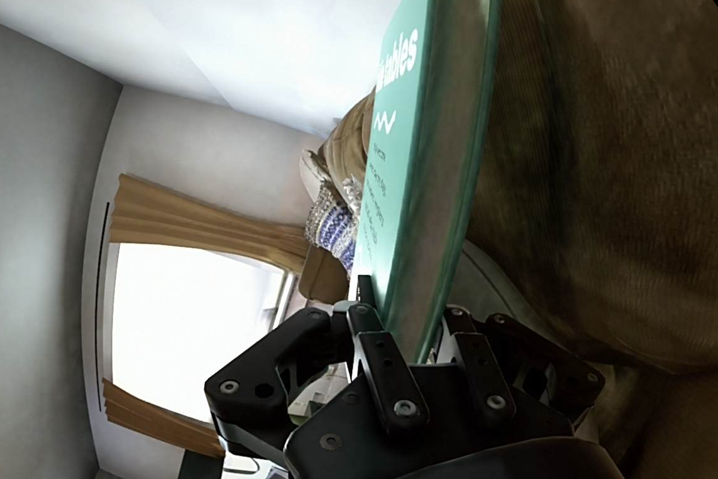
Query: Which lies nearer to the arm's fingertips, pixel (x=513, y=302) or pixel (x=380, y=153)? Return JSON.
Result: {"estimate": "pixel (x=380, y=153)"}
Query: how far is the hand from pixel (x=588, y=360) at the finger tips
Use cm. Return JSON.
Result: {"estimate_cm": 21.9}
